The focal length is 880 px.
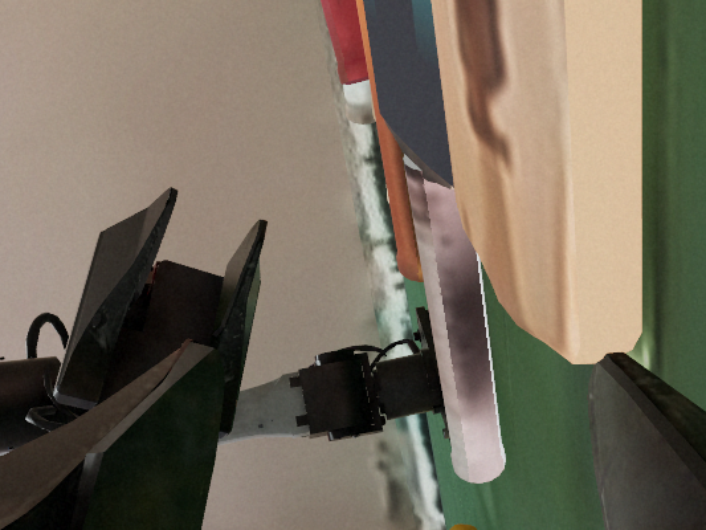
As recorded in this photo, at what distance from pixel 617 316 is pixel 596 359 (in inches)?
0.74

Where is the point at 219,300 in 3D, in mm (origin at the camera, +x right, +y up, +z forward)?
(-82, -21, 543)

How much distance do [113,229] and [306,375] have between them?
16.27 inches

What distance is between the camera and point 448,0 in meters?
0.278

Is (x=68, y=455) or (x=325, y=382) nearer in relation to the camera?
(x=68, y=455)

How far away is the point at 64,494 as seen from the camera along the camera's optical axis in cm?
9.2

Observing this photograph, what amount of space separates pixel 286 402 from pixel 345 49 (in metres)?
0.411

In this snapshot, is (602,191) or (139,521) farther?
(602,191)

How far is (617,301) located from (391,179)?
0.366m

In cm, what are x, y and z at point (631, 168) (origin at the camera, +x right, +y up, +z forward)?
(7.2, 2.5, 22.5)

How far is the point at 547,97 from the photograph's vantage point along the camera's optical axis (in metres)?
0.224

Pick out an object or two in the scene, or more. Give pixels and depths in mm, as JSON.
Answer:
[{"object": "plain wooden bat", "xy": [513, 113], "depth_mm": 249}]

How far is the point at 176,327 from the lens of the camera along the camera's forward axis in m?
0.522

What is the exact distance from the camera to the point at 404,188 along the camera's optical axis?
598 millimetres

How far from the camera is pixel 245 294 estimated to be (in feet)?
1.606

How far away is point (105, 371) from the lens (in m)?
0.476

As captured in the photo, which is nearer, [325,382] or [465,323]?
[465,323]

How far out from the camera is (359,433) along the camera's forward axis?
2.929 ft
